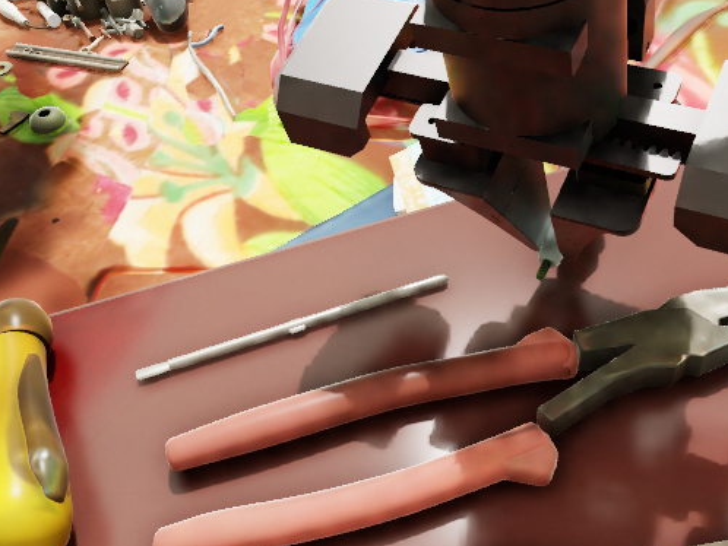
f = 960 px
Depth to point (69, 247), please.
592 mm
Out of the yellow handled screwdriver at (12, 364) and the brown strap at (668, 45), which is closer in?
the yellow handled screwdriver
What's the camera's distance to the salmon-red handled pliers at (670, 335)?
354 mm
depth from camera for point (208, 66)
711 mm
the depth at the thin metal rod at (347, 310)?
397 mm
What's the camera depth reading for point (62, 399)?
390 mm
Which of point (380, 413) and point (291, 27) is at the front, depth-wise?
point (380, 413)
